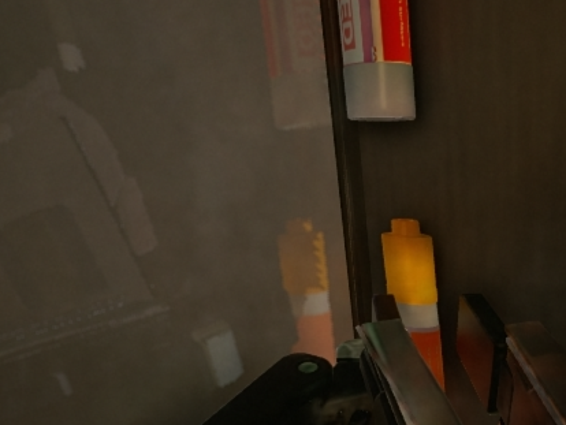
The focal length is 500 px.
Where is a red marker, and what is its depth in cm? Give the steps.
Pixel: (372, 73)
Edges: (340, 35), (408, 30)
Apparent size = √((408 - 340)² + (35 - 30)²) = 68 px
Real size ≈ 2.2 cm
Distance from the camera = focal length · real size / apparent size = 500 · 2.2 / 68 = 16.2 cm
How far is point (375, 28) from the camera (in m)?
0.15
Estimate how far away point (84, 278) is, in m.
0.09
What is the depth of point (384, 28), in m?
0.15
